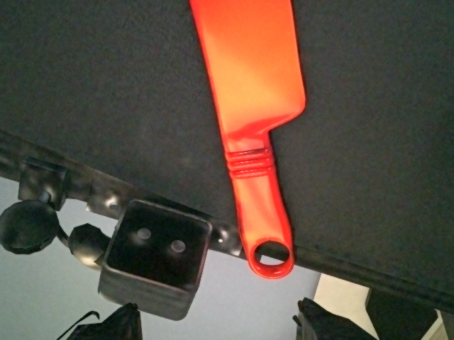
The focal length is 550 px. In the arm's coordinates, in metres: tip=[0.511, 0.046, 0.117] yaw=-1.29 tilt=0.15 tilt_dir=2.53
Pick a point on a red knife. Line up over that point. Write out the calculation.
Red knife: pixel (254, 63)
Spot straight below the gripper: (250, 100)
Error right in the image ≈ 0.001 m
Error up in the image ≈ 0.017 m
Image right, in the arm's axes = (cos(yaw), sin(yaw)) = (cos(-1.29), sin(-1.29)) = (0.277, -0.961)
Image up, in the arm's axes = (-sin(yaw), cos(yaw)) = (0.961, 0.277)
Move = error right × image right + error up × image up = 0.001 × (0.277, -0.961) + 0.017 × (0.961, 0.277) = (0.017, 0.004) m
Goal = tip + move = (0.511, 0.046) + (0.017, 0.004) = (0.528, 0.050) m
Distance to move = √(0.017² + 0.004²) = 0.017 m
Already lined up (within 0.02 m)? 0.017 < 0.02, so yes
